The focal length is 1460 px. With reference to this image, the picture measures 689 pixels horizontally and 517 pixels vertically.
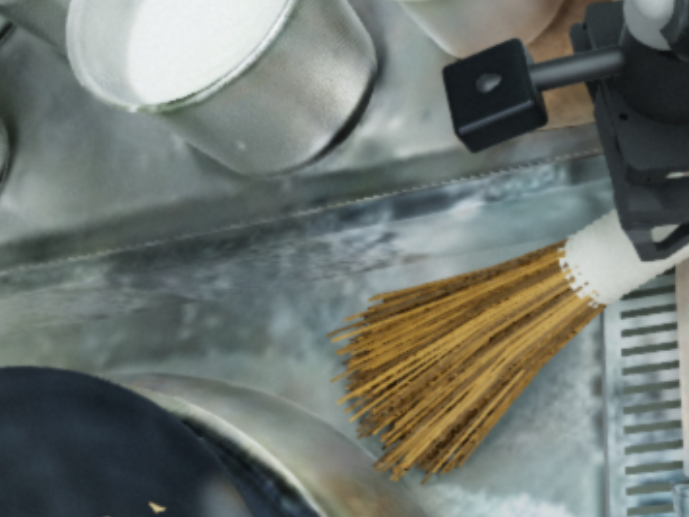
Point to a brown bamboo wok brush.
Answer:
[517, 324]

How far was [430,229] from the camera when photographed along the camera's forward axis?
0.93m

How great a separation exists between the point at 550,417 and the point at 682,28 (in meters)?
0.35

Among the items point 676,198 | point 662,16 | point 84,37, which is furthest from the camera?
point 84,37

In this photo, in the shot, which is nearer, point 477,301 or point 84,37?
point 477,301

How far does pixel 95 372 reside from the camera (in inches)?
42.39

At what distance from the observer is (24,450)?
85.6 centimetres

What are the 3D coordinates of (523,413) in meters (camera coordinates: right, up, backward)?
(0.110, -0.095, -0.897)

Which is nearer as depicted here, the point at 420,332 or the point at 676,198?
the point at 676,198

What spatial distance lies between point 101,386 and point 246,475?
10.9 cm

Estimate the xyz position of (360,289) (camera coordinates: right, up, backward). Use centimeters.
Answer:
(1.1, -2.1, -99.3)

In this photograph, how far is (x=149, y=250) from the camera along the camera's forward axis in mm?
1016

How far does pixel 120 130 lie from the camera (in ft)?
3.54

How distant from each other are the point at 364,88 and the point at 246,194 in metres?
0.11

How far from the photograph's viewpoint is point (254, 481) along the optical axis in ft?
2.78

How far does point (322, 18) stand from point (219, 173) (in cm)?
16.3

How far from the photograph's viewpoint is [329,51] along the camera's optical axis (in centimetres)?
91.4

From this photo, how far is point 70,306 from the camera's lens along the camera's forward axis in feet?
3.53
